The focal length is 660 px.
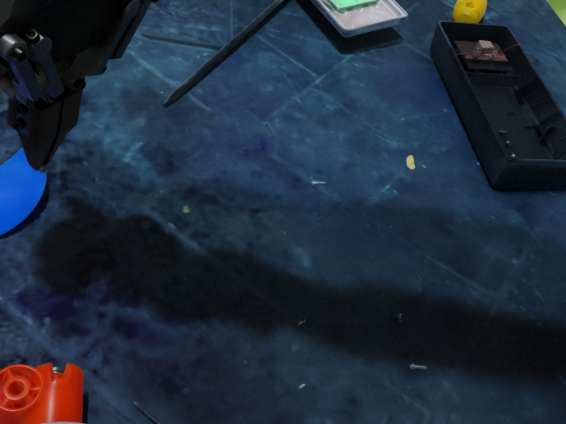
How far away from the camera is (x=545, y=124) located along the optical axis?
56.7cm

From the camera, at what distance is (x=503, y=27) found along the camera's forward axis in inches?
24.69

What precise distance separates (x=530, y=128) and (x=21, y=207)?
421 millimetres

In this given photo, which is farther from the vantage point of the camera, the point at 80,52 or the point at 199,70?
the point at 199,70

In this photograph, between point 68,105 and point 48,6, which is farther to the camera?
point 68,105

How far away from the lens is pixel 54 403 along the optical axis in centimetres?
29.9

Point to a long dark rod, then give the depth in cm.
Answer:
(181, 88), 51.6 cm

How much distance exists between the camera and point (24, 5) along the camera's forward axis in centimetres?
24.4

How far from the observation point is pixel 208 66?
0.54 m

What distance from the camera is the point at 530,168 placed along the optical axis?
504 millimetres

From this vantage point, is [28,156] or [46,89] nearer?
[46,89]

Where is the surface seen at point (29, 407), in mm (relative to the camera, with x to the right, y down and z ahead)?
(-113, 87, 296)

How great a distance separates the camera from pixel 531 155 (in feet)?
1.80

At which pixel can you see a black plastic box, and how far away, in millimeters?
(517, 107), 592 millimeters

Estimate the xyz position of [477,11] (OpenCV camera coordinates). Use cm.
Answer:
(19.4, -20.0, 64.8)

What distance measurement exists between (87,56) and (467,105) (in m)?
0.35

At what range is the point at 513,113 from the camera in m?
0.58

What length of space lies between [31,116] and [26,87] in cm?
4.5

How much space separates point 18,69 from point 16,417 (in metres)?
0.15
